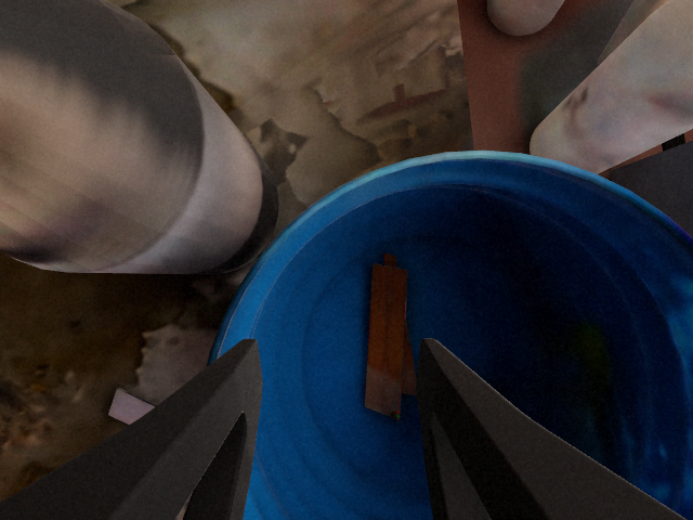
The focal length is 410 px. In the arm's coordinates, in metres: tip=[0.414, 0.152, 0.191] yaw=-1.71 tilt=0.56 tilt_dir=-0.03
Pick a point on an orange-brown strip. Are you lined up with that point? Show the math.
Orange-brown strip: pixel (384, 385)
Going straight down, the gripper lands at: (362, 309)
Offset right in the picture ≈ 0.013 m
Offset up in the picture ≈ -0.046 m
Picture right, in the arm's axes = (cos(yaw), sin(yaw)) = (cos(-1.71), sin(-1.71)) = (-0.139, -0.990)
Picture up, in the arm's axes = (-sin(yaw), cos(yaw)) = (0.990, -0.139)
Move = offset right × picture right + offset up × picture up = 0.013 × (-0.139, -0.990) + (-0.046) × (0.990, -0.139) = (-0.047, -0.006) m
New position = tip + move = (0.414, 0.152) + (-0.047, -0.006) = (0.367, 0.146) m
Distance to move = √((-0.047)² + (-0.006)²) = 0.047 m
Lined up (within 0.02 m)? 0.047 ≥ 0.02, so no
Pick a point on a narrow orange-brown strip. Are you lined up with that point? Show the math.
Narrow orange-brown strip: pixel (407, 388)
Going straight down, the gripper lands at: (362, 309)
Offset right in the picture ≈ 0.028 m
Offset up in the picture ≈ -0.049 m
Picture right, in the arm's axes = (cos(yaw), sin(yaw)) = (cos(-1.71), sin(-1.71)) = (-0.139, -0.990)
Picture up, in the arm's axes = (-sin(yaw), cos(yaw)) = (0.990, -0.139)
Move = offset right × picture right + offset up × picture up = 0.028 × (-0.139, -0.990) + (-0.049) × (0.990, -0.139) = (-0.052, -0.021) m
New position = tip + move = (0.414, 0.152) + (-0.052, -0.021) = (0.362, 0.131) m
Distance to move = √((-0.052)² + (-0.021)²) = 0.056 m
Lined up (within 0.02 m)? 0.056 ≥ 0.02, so no
